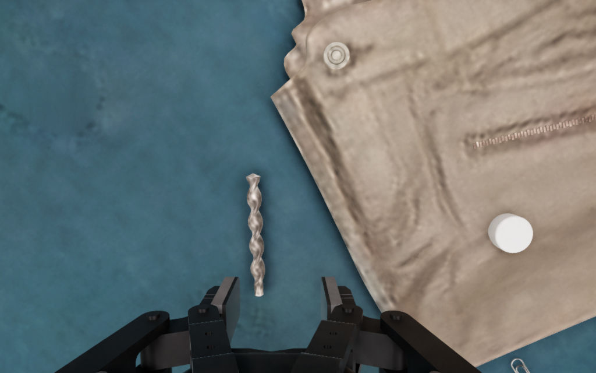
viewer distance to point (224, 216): 26.8 cm
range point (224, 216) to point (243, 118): 6.4 cm
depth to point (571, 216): 23.9 cm
